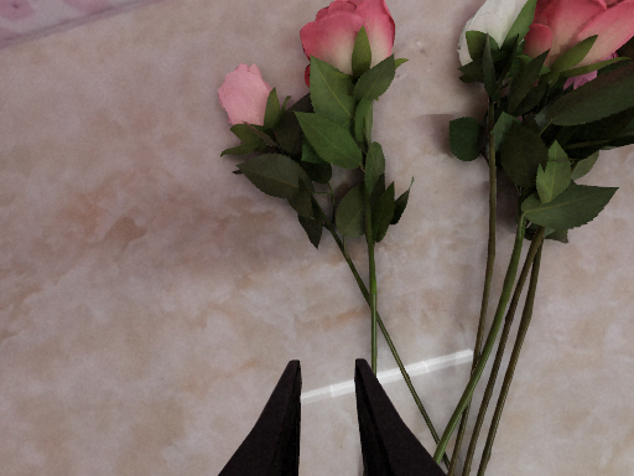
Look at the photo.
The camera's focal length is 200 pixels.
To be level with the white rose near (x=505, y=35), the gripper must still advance 0.141 m.
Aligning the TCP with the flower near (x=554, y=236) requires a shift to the right.
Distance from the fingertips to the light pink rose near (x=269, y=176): 0.135 m.
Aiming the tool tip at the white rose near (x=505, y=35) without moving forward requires 0.139 m to the right and 0.181 m up.
